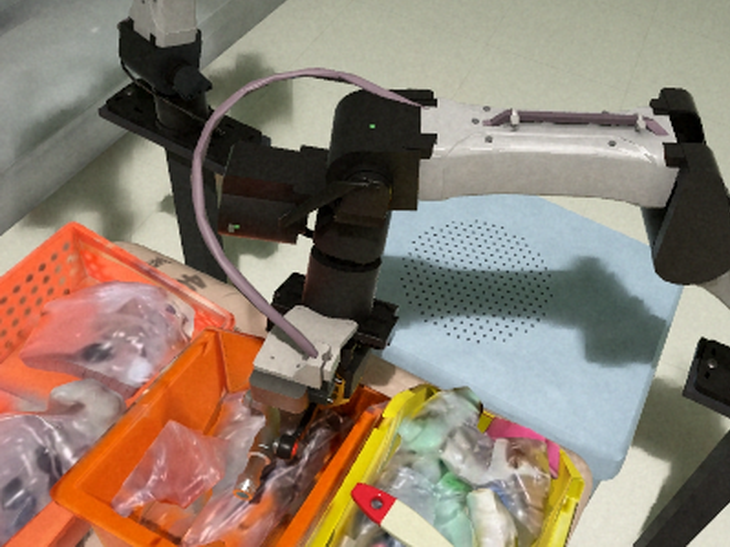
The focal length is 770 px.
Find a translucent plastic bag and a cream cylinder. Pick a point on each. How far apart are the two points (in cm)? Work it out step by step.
Translucent plastic bag: pixel (167, 458), depth ≈ 57.4 cm
Cream cylinder: pixel (493, 516), depth ≈ 55.8 cm
Difference across the image ≈ 24.6 cm
Depth difference = 57.4 - 55.8 = 1.6 cm
Straight-line distance = sqrt(difference across the image^2 + depth difference^2) = sqrt(24.6^2 + 1.6^2) = 24.7 cm
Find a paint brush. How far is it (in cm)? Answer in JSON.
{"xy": [407, 535], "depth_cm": 53.3}
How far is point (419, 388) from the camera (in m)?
0.67
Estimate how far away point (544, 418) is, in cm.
91.8
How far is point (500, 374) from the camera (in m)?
0.95
